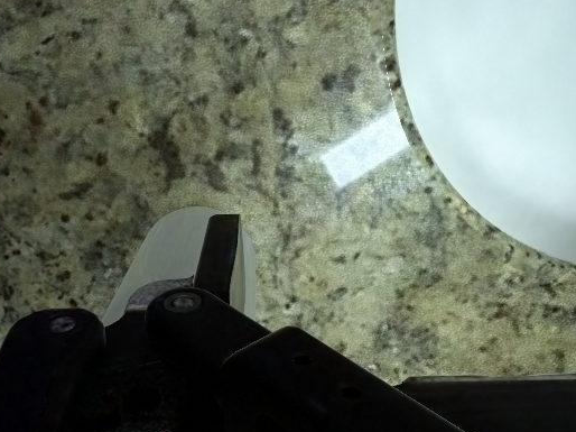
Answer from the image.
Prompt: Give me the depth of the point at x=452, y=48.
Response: Looks like 45.6 centimeters.

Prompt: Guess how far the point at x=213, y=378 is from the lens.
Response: Roughly 9.8 centimeters.

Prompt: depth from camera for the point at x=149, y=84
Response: Close to 35.0 centimeters.

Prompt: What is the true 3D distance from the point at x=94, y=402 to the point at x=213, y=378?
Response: I'd say 2.3 centimeters.

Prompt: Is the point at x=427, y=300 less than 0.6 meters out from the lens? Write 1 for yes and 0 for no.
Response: 1

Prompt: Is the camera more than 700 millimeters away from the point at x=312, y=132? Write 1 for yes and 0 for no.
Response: 0

